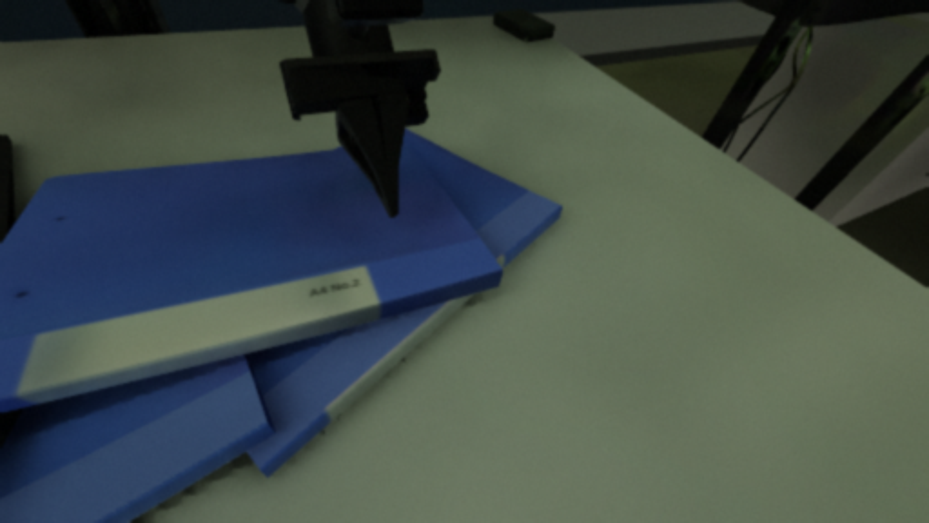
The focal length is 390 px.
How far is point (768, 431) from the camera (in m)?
0.265
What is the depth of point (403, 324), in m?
0.274
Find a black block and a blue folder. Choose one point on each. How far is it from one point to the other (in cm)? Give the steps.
Black block: pixel (543, 29), depth ≈ 71.0 cm
Blue folder: pixel (307, 376), depth ≈ 24.6 cm
Difference in the image plane ≈ 54.4 cm
Depth difference = 71.0 - 24.6 = 46.4 cm
Distance = sqrt(difference in the image plane^2 + depth difference^2) = sqrt(54.4^2 + 46.4^2) = 71.5 cm
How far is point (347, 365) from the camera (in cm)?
25.1
